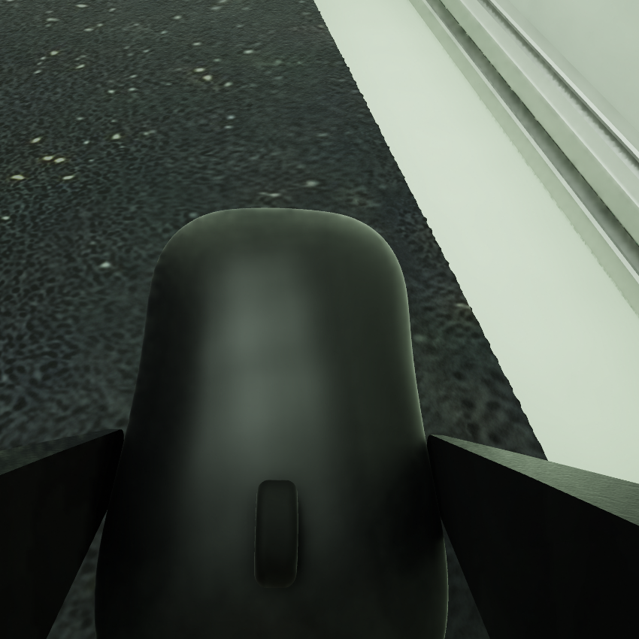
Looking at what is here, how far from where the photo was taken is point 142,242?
256 millimetres

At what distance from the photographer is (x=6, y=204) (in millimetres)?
263

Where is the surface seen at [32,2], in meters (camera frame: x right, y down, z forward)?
(-0.220, -0.243, 0.390)

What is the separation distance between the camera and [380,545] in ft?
0.310

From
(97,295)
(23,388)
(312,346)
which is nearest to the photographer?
(312,346)

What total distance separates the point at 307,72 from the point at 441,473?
32.6 cm

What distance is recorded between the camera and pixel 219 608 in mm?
89

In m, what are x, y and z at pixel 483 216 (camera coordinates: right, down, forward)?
(0.095, -0.060, 0.309)

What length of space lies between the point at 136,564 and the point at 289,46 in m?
0.378

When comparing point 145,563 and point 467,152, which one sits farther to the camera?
point 467,152

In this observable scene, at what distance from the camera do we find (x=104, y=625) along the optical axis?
0.092m

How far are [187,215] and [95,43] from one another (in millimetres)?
191

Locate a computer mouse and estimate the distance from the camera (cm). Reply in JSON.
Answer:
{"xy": [310, 378], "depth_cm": 10.0}

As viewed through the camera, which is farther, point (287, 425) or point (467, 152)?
point (467, 152)

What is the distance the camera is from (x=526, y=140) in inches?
13.32

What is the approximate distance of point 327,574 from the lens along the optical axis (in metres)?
0.091

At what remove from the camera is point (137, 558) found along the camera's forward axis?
0.092 m

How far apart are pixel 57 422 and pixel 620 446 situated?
0.227m
